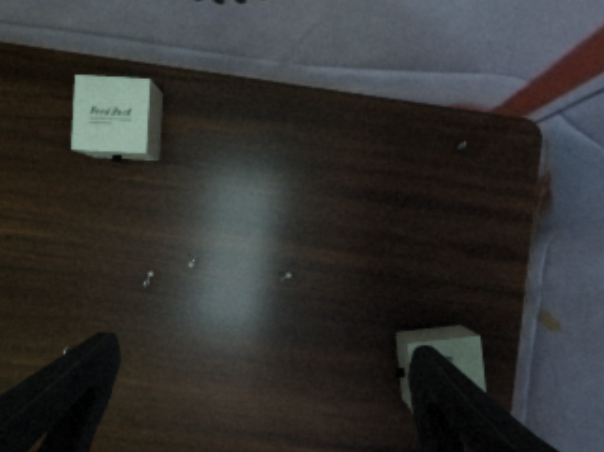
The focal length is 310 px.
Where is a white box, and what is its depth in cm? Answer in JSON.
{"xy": [105, 107], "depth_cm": 31.5}
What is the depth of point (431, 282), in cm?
35.5
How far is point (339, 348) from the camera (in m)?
0.353
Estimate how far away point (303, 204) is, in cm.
35.3
